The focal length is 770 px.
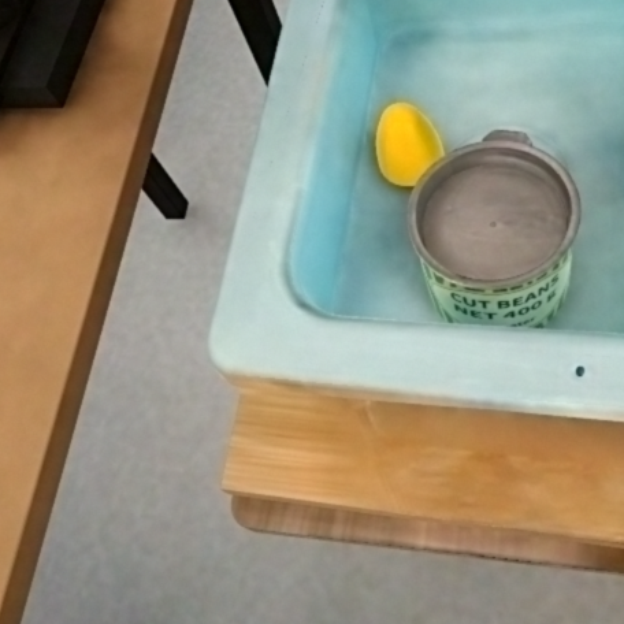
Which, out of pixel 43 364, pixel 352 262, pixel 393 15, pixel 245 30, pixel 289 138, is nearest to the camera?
pixel 289 138

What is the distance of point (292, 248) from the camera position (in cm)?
31.0

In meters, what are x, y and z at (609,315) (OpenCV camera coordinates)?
(0.126, 0.001, 0.318)

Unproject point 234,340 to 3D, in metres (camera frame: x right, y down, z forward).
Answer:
(-0.029, 0.010, 0.296)

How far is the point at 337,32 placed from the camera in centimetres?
35.1

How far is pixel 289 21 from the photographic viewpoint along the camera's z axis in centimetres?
35.9

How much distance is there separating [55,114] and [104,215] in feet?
0.332

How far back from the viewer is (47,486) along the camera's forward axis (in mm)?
429

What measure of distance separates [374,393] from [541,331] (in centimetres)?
6.3

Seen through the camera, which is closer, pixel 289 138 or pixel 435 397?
pixel 435 397

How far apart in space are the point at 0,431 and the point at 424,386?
274 millimetres

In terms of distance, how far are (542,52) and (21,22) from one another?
14.17 inches

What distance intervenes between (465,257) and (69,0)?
15.42 inches

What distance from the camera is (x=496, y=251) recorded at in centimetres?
29.3

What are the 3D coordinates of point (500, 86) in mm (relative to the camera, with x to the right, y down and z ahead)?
(96, -114, 380)

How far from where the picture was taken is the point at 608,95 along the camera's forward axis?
1.189 feet

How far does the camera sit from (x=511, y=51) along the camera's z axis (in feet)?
1.270

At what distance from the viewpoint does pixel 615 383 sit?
0.830ft

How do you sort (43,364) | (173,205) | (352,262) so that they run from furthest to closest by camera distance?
(173,205)
(43,364)
(352,262)

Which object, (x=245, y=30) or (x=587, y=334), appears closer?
(x=587, y=334)

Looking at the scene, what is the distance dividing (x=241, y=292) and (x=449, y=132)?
5.74 inches

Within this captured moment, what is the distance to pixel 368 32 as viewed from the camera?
1.279 feet
